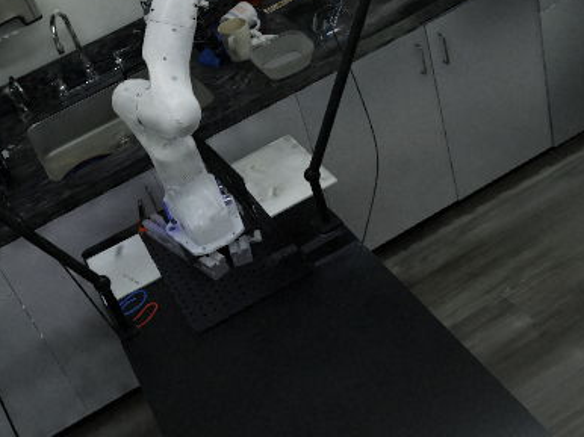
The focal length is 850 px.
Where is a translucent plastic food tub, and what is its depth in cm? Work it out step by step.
Pixel: (288, 55)
Edge pixels: (257, 67), (311, 40)
Apparent size = √((311 − 257)² + (67 − 40)²) = 60 px
Actual size ≈ 17.8 cm
Depth = focal length × actual size ÷ apparent size = 850 × 17.8 ÷ 60 = 252.2 cm
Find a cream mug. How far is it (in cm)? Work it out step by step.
Pixel: (230, 29)
Edge pixels: (230, 19), (243, 60)
Apparent size = √((243 − 230)² + (60 − 19)²) = 43 px
Actual size ≈ 13.4 cm
Depth = focal length × actual size ÷ apparent size = 850 × 13.4 ÷ 43 = 264.9 cm
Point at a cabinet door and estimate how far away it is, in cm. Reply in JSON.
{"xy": [509, 124], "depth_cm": 286.8}
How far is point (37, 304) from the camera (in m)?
2.391
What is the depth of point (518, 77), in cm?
279.3
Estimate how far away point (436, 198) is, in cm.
288.0
